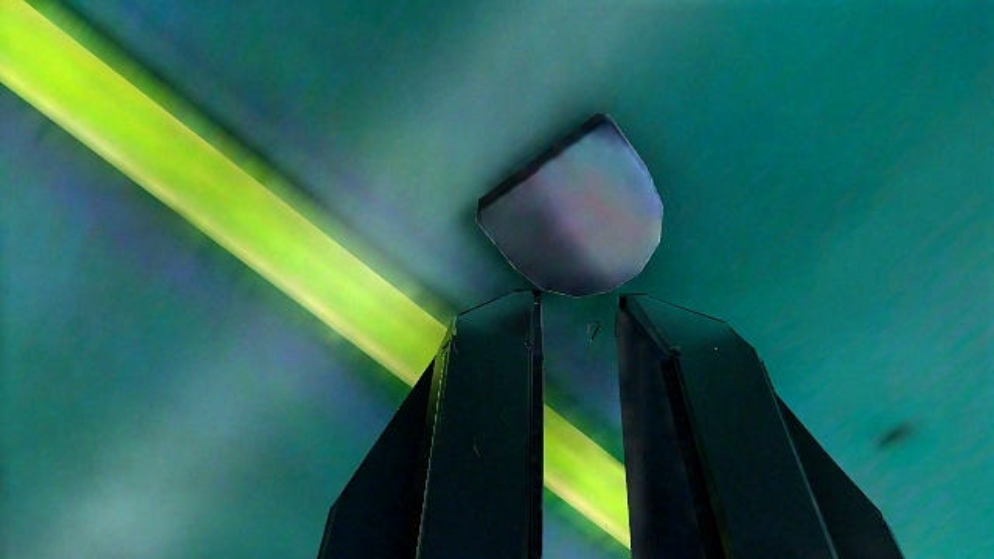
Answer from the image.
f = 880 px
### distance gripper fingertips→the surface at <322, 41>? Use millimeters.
42 mm

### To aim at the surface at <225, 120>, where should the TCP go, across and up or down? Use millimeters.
Left: 41 mm / up: 21 mm

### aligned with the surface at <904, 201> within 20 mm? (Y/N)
N

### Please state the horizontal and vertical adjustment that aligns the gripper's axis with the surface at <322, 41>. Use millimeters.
Left: 29 mm / up: 30 mm

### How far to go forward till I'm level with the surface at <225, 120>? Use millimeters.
6 mm

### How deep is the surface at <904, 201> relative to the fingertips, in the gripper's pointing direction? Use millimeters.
5 mm

